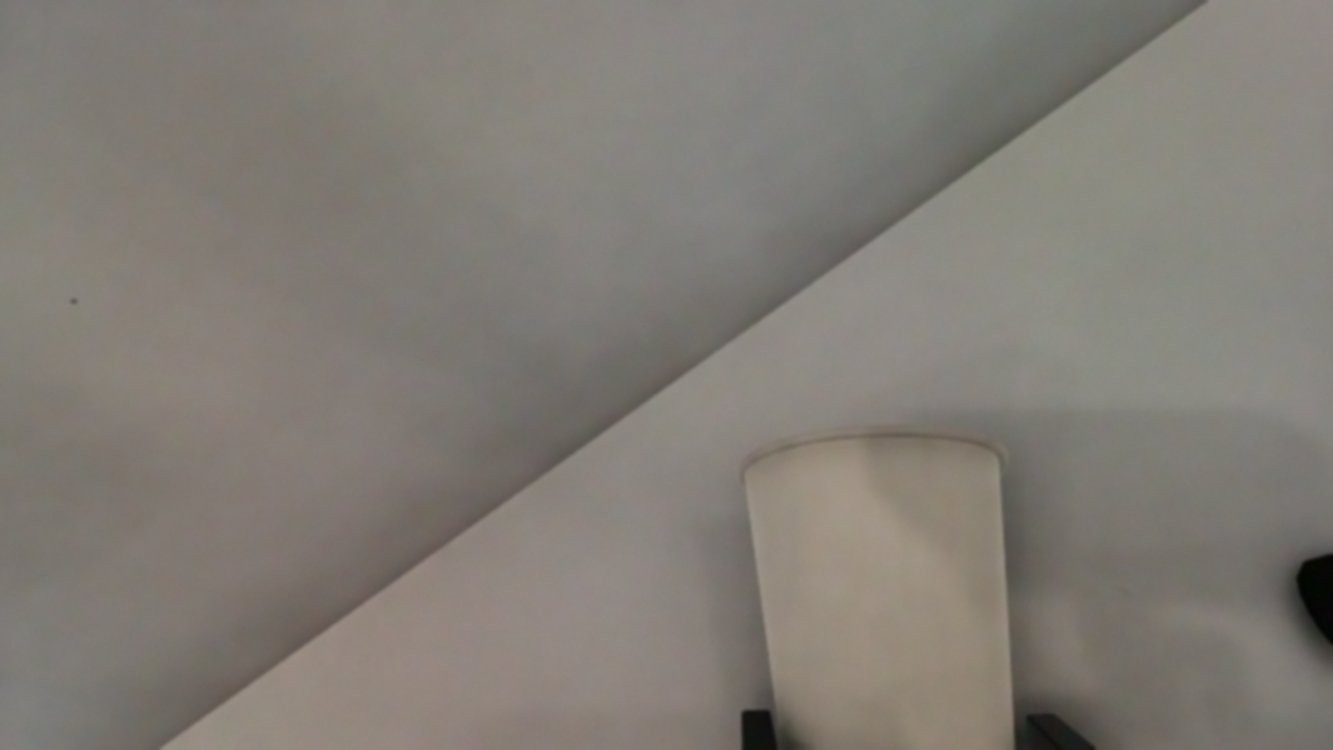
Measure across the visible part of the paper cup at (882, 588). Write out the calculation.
Physical size ~ 5.7 cm
Opposite edges: (760, 591), (1006, 586)
Size in pixels = sqrt((1006 - 760)**2 + (591 - 586)**2) = 246 px
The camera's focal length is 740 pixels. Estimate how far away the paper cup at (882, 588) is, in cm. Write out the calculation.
Distance from the camera = focal length * physical size / size in pixels = 740 * 5.7 / 246 = 17.1 cm
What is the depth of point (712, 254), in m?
0.28
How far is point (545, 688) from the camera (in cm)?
25.3
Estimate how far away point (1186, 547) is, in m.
0.19
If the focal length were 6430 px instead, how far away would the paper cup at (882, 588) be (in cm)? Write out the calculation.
Distance from the camera = focal length * physical size / size in pixels = 6430 * 5.7 / 246 = 149.0 cm
